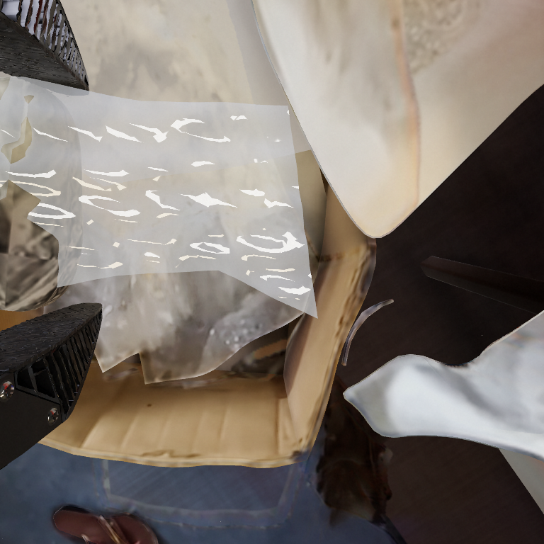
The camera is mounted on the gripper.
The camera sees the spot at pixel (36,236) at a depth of 6 in.
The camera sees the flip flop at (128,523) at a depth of 39 in.
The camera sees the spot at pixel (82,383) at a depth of 6 in.
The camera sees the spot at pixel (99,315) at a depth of 7 in.
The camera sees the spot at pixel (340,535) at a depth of 41 in.
